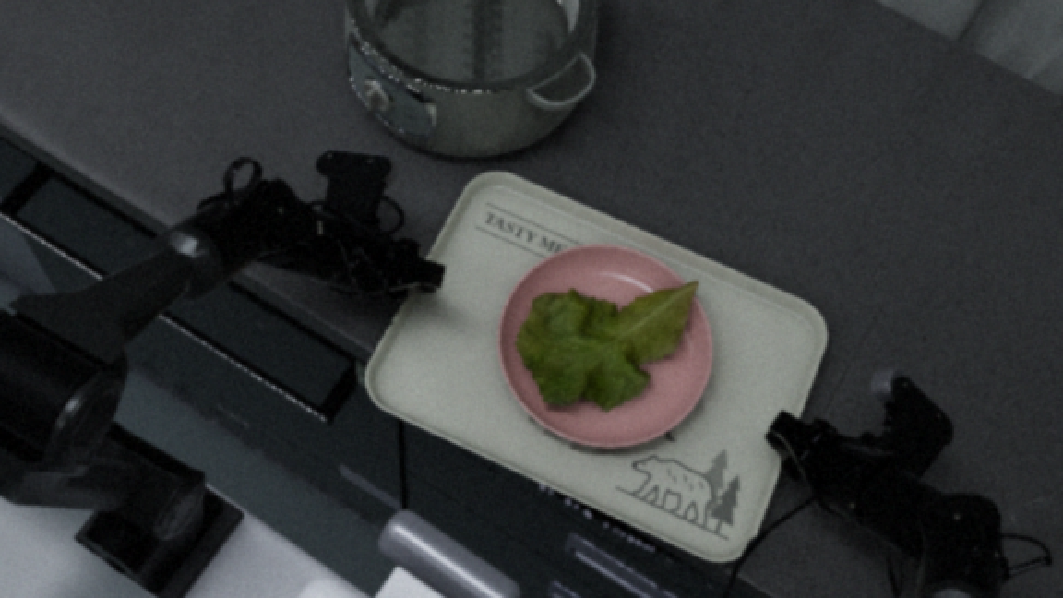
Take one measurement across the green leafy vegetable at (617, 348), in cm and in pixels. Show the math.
Actual size ~ 14.7 cm
Edge pixels: (520, 354), (679, 345)
Size in the image = sqrt((679 - 520)**2 + (354 - 345)**2) = 159 px
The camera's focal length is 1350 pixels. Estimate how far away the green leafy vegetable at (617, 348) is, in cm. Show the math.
Distance from the camera = focal length * actual size / size in the image = 1350 * 14.7 / 159 = 124.8 cm
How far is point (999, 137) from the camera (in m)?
1.417
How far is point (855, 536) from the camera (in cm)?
119.9
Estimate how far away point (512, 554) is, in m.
1.644
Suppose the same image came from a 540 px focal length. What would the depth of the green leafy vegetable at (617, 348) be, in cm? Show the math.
Distance from the camera = focal length * actual size / size in the image = 540 * 14.7 / 159 = 49.9 cm
